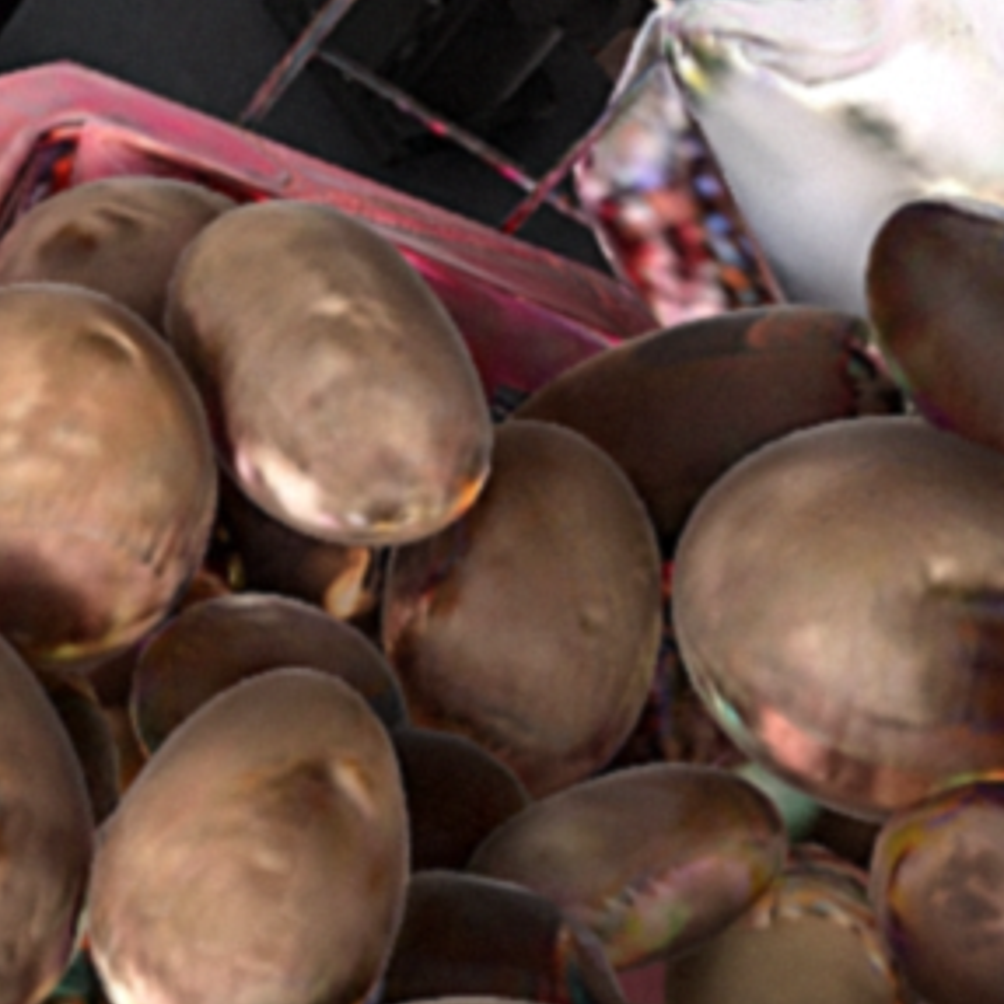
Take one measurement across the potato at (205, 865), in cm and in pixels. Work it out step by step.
True size ≈ 4.9 cm
Edges: (91, 865), (408, 865)
Size in pixels = 408 - 91 = 317 px
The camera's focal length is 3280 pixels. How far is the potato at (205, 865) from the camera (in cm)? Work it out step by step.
Depth = focal length × true size / size in pixels = 3280 × 4.9 / 317 = 50.7 cm
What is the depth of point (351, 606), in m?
0.596
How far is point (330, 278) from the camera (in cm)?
55.7
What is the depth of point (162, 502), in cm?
54.4
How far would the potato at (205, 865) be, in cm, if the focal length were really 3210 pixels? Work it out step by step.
Depth = focal length × true size / size in pixels = 3210 × 4.9 / 317 = 49.6 cm
